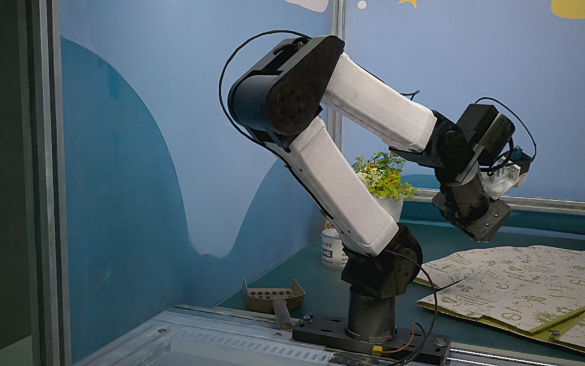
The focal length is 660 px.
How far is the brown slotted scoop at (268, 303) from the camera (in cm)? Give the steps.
True span ≈ 8.7 cm
Edge pixels: (245, 302), (302, 305)
Span in pixels = √((302 − 245)² + (305 − 302)²) = 57 px
Distance = focal length × true span / span in pixels = 660 × 8.7 / 57 = 100.7 cm
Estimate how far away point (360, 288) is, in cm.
83.9
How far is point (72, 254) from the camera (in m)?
0.763
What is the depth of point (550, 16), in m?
1.447
